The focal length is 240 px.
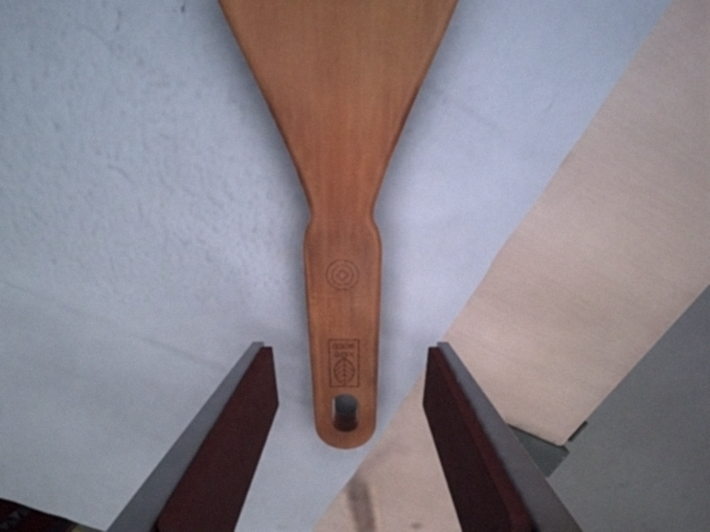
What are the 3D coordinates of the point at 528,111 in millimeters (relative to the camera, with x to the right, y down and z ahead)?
(56, -50, 78)

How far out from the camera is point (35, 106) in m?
0.077

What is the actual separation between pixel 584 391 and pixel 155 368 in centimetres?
20.5

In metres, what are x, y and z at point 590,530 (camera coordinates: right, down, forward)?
(1.019, 1.147, 1.048)

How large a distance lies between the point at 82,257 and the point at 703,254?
257 mm

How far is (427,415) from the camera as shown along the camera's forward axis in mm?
74

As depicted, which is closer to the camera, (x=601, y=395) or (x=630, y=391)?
(x=601, y=395)

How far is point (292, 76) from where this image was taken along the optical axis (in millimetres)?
61

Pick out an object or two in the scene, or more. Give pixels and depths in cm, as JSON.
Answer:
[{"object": "brown wooden spatula", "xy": [299, 64], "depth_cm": 6.0}]

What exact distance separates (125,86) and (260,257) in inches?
2.60

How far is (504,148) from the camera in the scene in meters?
0.081

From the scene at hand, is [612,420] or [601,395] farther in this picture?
[612,420]

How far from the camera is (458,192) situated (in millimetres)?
85

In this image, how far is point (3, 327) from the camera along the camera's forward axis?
0.096 meters

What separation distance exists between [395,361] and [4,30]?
16.7 cm

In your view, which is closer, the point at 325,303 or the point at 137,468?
the point at 325,303

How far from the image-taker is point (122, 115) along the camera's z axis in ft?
0.256

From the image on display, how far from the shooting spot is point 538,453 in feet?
0.428
